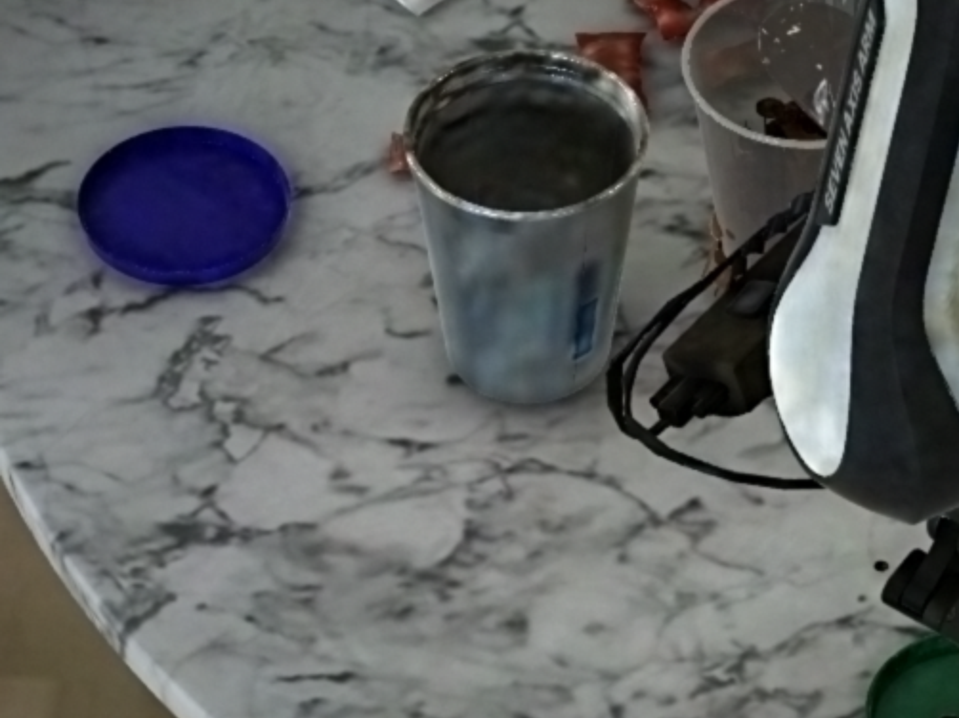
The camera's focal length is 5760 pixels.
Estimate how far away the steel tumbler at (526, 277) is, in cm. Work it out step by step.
Actual size ≈ 14.2 cm
Edges: (526, 50), (526, 402)
Size in the image = 402 − 50 = 352 px
Distance = focal length × actual size / size in the image = 5760 × 14.2 / 352 = 232.4 cm
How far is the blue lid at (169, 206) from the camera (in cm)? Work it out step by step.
Actual size ≈ 8.8 cm
Edges: (76, 206), (289, 206)
Size in the image = 289 − 76 = 213 px
Distance = focal length × actual size / size in the image = 5760 × 8.8 / 213 = 238.0 cm
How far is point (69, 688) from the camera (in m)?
3.19
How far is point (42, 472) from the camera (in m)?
2.29
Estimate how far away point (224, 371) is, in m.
2.33
